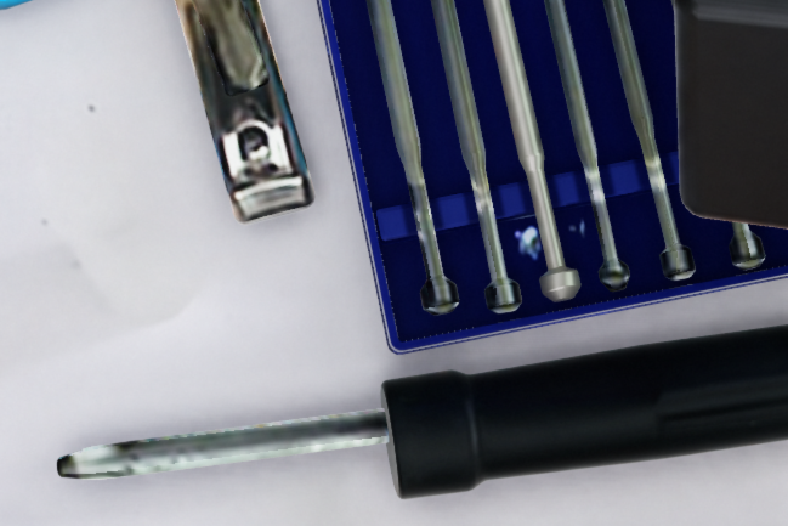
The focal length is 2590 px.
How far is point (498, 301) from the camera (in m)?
0.409
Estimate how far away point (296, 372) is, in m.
0.414
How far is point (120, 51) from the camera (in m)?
0.423
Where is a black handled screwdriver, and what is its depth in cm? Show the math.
Pixel: (650, 389)
Endpoints: (419, 374), (436, 495)
Size in the image = √((436 − 419)² + (495 − 374)²) = 122 px
Physical size ≈ 1.9 cm
Depth = focal length × physical size / size in the image = 2590 × 1.9 / 122 = 40.3 cm
